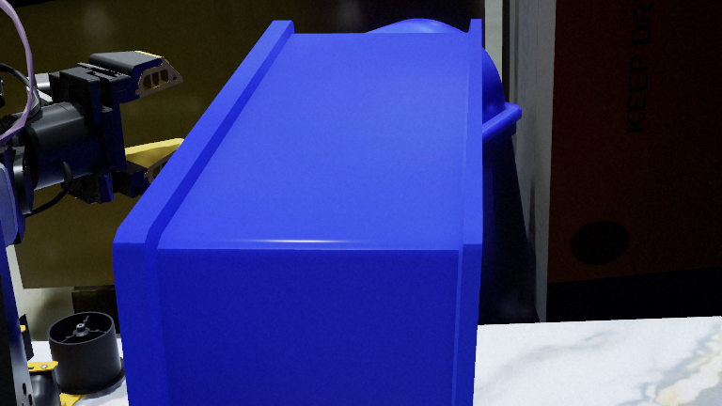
pixel (513, 226) compared to pixel (228, 200), nearer: pixel (228, 200)
measured depth of pixel (517, 182) (millimeters): 2243
est. distance pixel (556, 372) to pixel (228, 200) (millimeters): 622
lens-to-pixel (7, 326) distance (millimeters): 409
